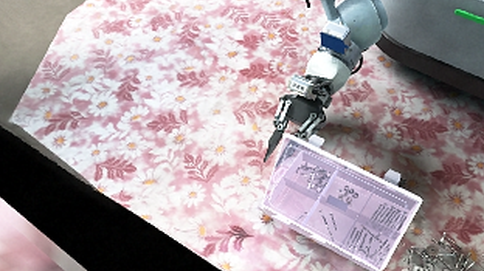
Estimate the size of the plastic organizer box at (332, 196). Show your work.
Physical size: about 23.9 cm
Edges: (274, 167), (404, 232)
Apparent size = sqrt((404 - 274)^2 + (232 - 167)^2) = 145 px
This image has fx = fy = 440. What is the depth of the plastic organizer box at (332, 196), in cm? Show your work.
Distance = focal length * physical size / apparent size = 440 * 23.9 / 145 = 72.5 cm
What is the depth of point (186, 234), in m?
0.855
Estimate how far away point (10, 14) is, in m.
1.262
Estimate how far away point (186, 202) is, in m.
0.895
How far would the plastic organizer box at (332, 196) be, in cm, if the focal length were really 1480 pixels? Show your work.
Distance = focal length * physical size / apparent size = 1480 * 23.9 / 145 = 243.9 cm
